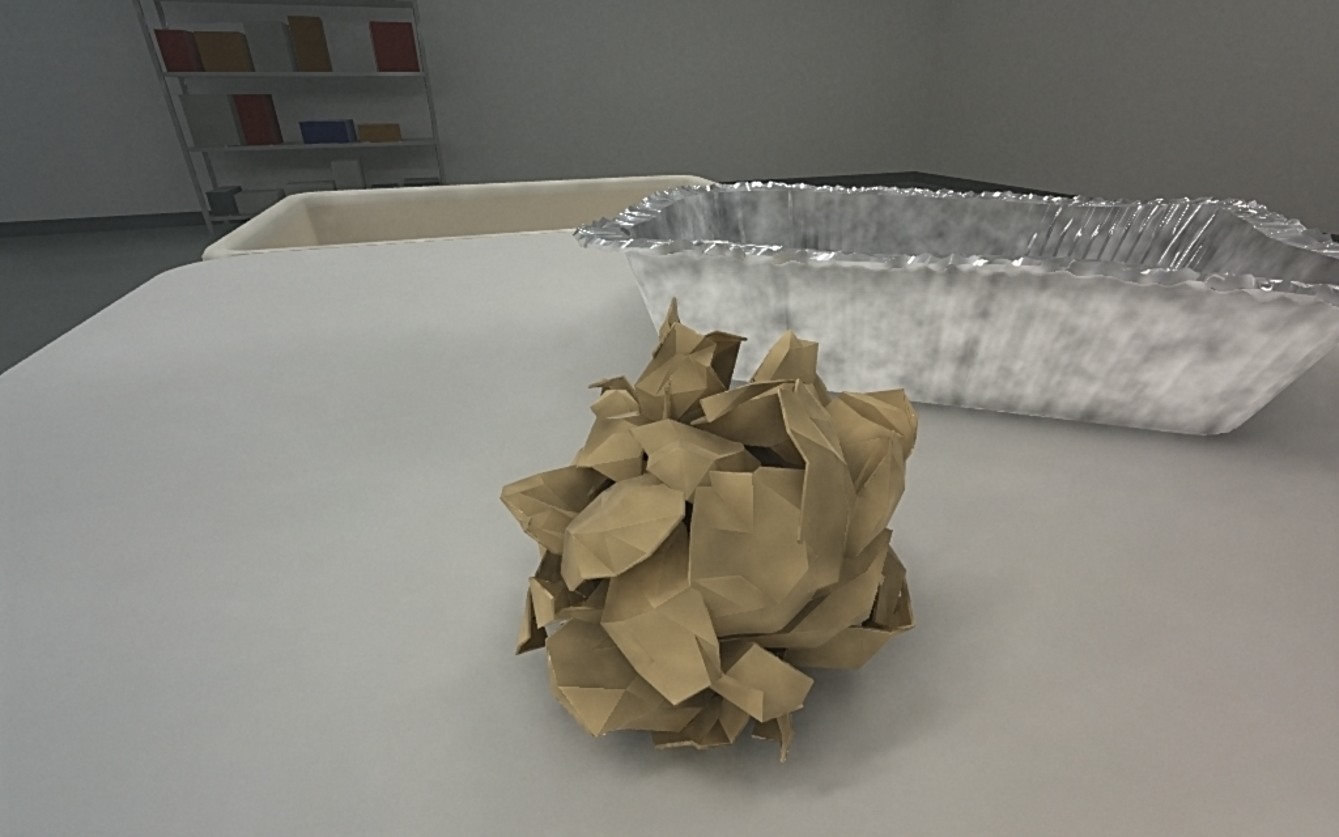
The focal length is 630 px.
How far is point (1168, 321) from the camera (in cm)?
16.2
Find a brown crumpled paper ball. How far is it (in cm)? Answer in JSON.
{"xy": [728, 551], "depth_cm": 7.6}
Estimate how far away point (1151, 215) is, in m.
0.257
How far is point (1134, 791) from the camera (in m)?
0.089
